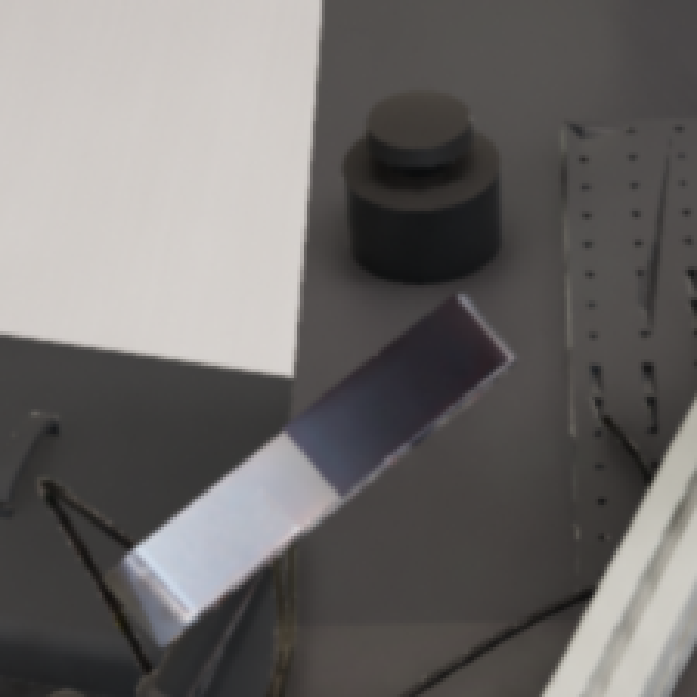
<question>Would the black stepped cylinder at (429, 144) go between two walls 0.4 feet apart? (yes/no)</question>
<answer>Yes.</answer>
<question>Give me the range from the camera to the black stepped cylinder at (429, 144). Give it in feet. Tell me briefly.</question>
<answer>That's 5.3 feet.</answer>
